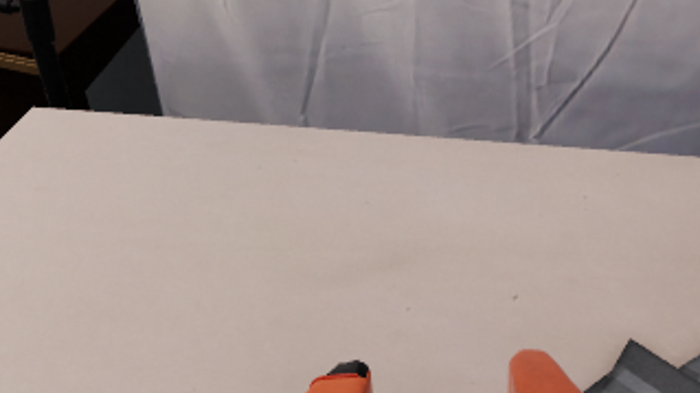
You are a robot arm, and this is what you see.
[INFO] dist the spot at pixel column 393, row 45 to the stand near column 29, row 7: 37.0 centimeters
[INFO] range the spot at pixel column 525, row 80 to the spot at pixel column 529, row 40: 4.5 centimeters
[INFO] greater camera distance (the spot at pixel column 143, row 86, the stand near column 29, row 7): The spot at pixel column 143, row 86
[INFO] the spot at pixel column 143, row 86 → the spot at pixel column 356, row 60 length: 39.7 centimeters
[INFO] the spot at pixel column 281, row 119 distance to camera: 85.4 centimeters
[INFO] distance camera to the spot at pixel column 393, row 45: 78.2 centimeters
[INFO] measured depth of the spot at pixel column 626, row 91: 76.4 centimeters
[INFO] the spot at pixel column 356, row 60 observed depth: 79.8 centimeters
